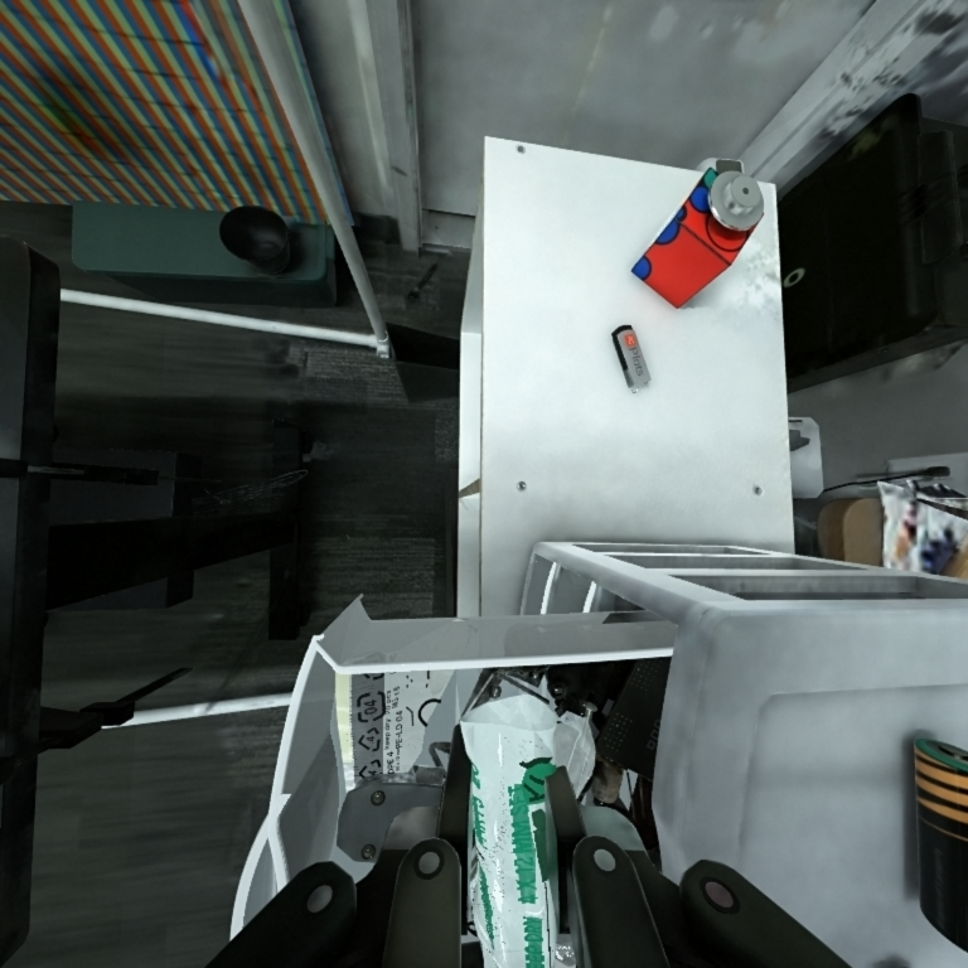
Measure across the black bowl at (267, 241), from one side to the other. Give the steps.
True span ≈ 14.3 cm
Edge pixels: (243, 260), (273, 211)
Span in the image = √((273 - 243)² + (260 - 211)²) = 57 px
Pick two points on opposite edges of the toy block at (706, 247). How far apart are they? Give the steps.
True span ≈ 5.9 cm
Edge pixels: (669, 218), (729, 266)
Span in the image = √((729 - 669)² + (266 - 218)²) = 77 px
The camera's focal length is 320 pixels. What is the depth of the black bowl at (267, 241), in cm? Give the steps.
Distance = focal length × true span / span in the image = 320 × 14.3 / 57 = 80.3 cm
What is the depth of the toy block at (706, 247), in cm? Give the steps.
Distance = focal length × true span / span in the image = 320 × 5.9 / 77 = 24.5 cm
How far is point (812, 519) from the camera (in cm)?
100.1
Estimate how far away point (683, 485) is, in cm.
28.9
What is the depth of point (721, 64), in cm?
71.6
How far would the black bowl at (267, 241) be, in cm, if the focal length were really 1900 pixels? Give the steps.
Distance = focal length × true span / span in the image = 1900 × 14.3 / 57 = 476.7 cm
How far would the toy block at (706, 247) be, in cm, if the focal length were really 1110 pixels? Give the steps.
Distance = focal length × true span / span in the image = 1110 × 5.9 / 77 = 85.1 cm
